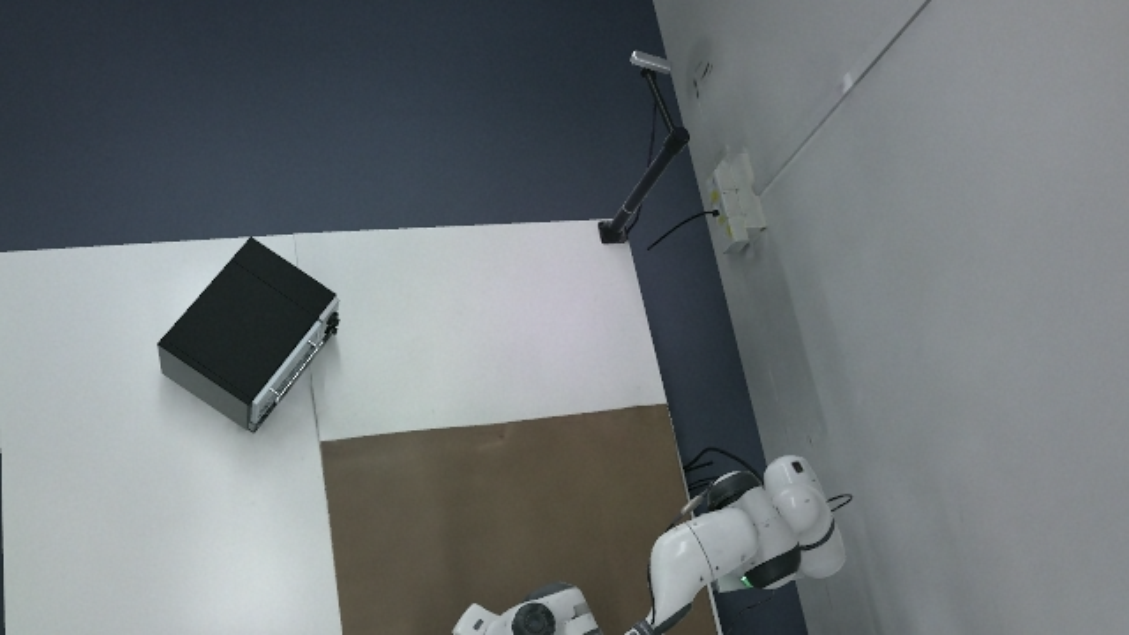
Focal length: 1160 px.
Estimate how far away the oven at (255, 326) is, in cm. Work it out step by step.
Real size ≈ 33.1 cm
Edge pixels: (197, 398), (301, 271)
Size in pixels = √((301 − 197)² + (398 − 271)²) = 164 px
Depth = focal length × real size / size in pixels = 1160 × 33.1 / 164 = 234.1 cm
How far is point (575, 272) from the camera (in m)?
2.748
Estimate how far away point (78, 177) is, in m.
3.291
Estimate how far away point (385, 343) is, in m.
2.553
